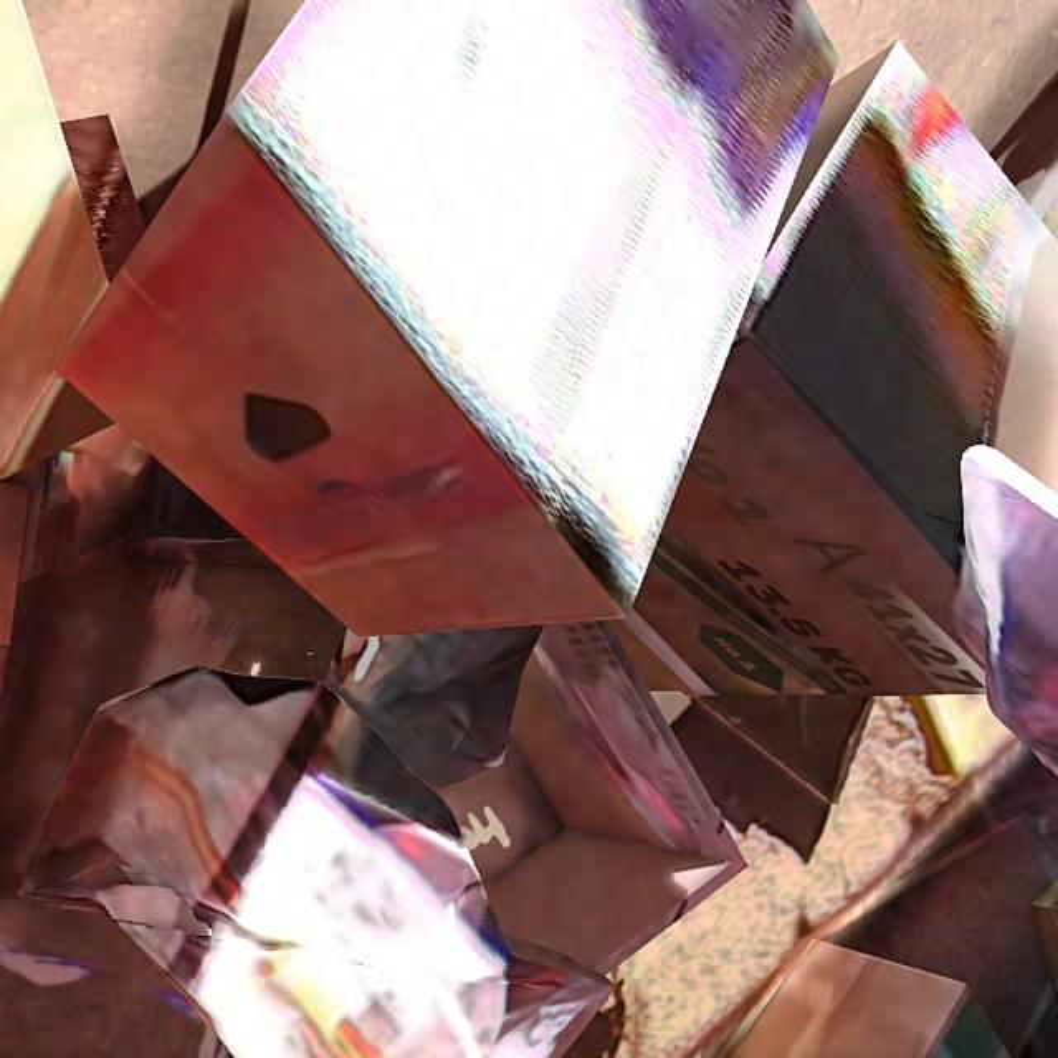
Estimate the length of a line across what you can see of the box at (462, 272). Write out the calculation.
Actual span ≈ 28.6 cm
Edges: (186, 168), (720, 371)
Span in pixels = sqrt((720 - 186)^2 + (371 - 168)^2) = 571 px
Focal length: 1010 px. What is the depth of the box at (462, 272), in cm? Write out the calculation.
Depth = focal length * actual span / span in pixels = 1010 * 28.6 / 571 = 50.6 cm
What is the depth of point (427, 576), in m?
0.58
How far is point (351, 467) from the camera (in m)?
0.54
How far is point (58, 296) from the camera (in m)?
0.62
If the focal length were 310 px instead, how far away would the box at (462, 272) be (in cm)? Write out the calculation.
Depth = focal length * actual span / span in pixels = 310 * 28.6 / 571 = 15.5 cm
